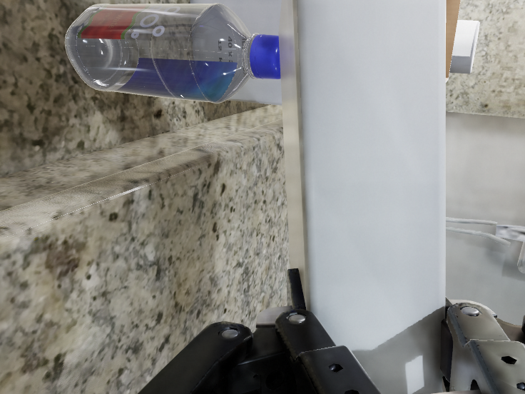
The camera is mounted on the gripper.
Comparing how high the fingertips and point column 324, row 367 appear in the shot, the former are higher.
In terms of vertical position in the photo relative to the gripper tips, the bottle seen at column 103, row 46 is further up.
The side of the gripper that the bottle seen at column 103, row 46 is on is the left.
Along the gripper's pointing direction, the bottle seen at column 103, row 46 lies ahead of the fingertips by 20.0 centimetres.
